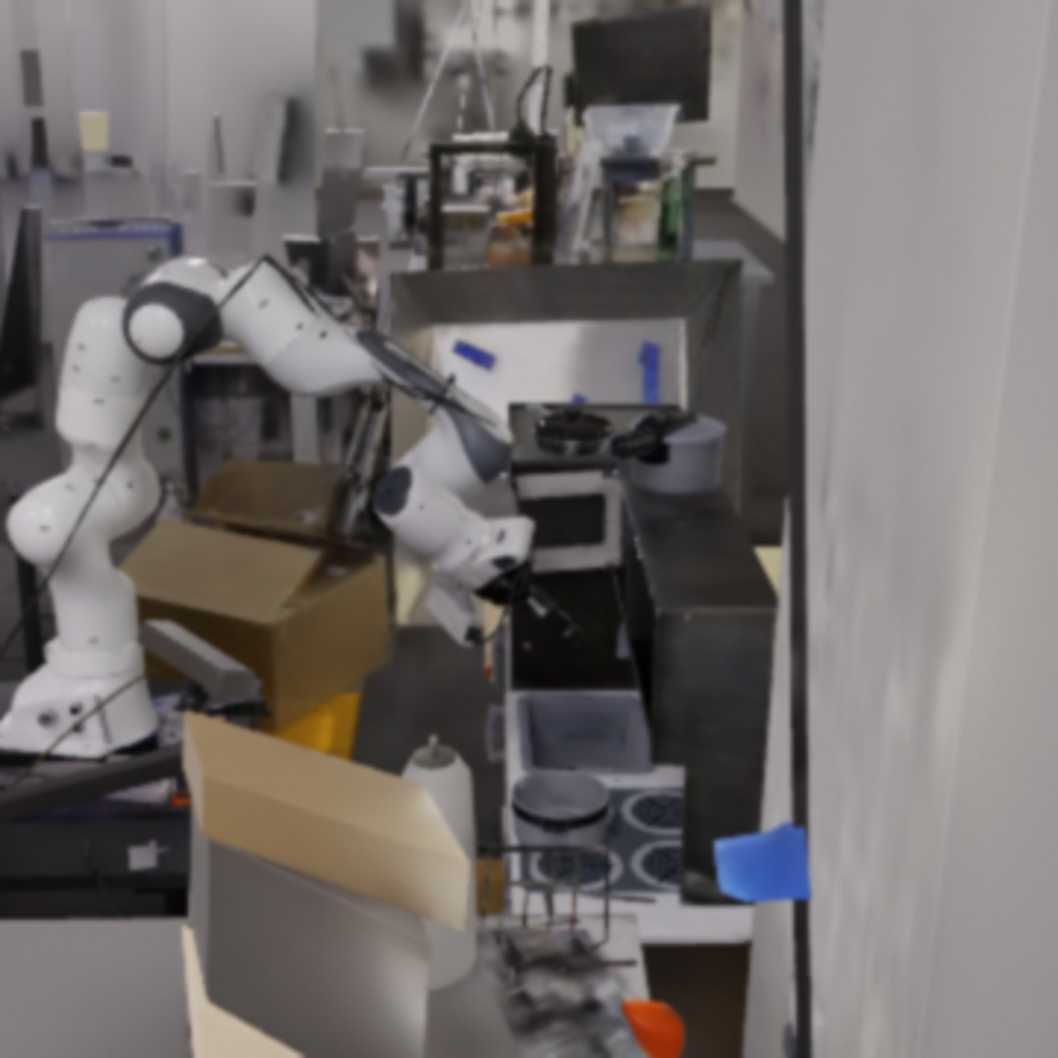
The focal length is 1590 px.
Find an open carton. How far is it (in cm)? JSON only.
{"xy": [286, 803], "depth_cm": 107.1}
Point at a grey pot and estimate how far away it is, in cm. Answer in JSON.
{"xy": [556, 806], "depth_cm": 207.5}
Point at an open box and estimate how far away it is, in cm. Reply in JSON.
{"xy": [360, 997], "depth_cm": 105.7}
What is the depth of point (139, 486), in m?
2.177
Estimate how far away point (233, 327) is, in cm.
199.8
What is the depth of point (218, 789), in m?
1.104
